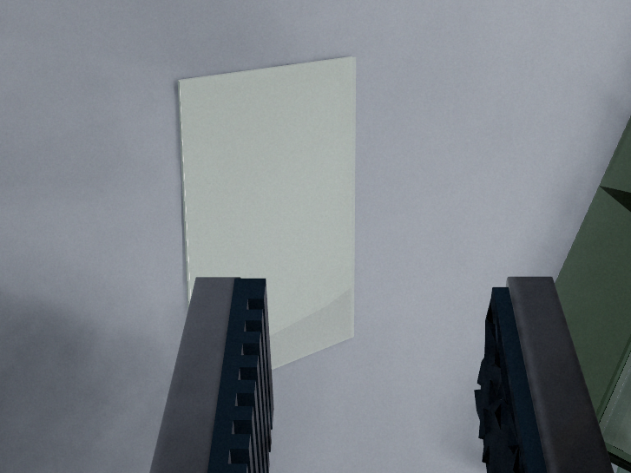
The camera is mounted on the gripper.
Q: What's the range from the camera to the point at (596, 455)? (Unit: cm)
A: 10.2 cm.
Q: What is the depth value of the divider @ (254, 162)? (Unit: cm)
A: 18.4 cm.
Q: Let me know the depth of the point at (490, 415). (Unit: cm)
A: 12.5 cm.
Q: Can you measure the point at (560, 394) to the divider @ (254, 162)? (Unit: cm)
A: 9.0 cm.
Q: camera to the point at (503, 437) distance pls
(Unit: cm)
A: 11.5 cm.
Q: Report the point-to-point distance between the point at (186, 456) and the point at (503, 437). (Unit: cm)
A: 3.7 cm.
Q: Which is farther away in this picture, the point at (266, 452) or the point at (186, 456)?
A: The point at (266, 452).
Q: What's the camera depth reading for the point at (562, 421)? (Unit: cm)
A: 10.6 cm.
